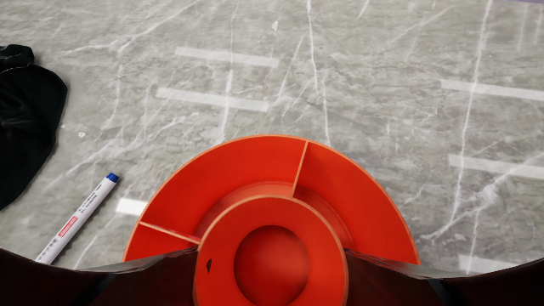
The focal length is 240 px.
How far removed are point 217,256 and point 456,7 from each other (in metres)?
0.411

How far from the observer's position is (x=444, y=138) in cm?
25.1

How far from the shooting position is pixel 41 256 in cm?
20.3

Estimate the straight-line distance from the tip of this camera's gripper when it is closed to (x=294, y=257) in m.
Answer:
0.086

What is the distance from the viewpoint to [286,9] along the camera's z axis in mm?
320

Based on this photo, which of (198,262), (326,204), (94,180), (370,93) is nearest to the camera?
(198,262)

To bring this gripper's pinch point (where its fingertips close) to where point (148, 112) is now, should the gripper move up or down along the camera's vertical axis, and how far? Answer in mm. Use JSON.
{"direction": "up", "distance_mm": 85}

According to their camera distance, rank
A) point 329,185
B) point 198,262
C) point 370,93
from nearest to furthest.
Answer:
point 198,262, point 329,185, point 370,93

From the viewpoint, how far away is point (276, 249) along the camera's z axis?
0.191 meters

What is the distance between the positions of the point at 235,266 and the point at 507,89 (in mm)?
340

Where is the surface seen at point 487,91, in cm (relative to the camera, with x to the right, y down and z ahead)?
(23.9, -6.8, 27.1)

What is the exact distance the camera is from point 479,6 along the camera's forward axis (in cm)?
31.9

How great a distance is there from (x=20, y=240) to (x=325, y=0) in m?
0.423

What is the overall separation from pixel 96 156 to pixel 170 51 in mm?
147

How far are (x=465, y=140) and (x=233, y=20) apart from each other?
30.0 cm

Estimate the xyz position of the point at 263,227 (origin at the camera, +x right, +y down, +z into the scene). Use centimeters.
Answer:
(-0.7, 6.0, 19.8)

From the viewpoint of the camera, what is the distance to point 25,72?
250 mm

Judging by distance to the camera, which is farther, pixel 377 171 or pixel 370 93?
pixel 370 93

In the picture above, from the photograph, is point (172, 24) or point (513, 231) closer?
point (513, 231)

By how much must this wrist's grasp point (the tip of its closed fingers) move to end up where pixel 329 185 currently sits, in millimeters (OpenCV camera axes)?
(44, -17, 67)

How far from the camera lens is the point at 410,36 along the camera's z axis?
30.1 cm

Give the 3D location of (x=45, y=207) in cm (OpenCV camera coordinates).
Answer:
(-21.3, 5.1, 22.9)

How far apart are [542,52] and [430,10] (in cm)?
13.6

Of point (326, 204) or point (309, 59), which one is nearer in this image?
point (326, 204)

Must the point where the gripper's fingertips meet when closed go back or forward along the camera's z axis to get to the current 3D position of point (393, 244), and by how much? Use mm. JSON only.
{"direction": "forward", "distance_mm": 25}

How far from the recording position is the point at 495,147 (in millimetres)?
246

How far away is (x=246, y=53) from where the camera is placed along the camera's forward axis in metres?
0.294
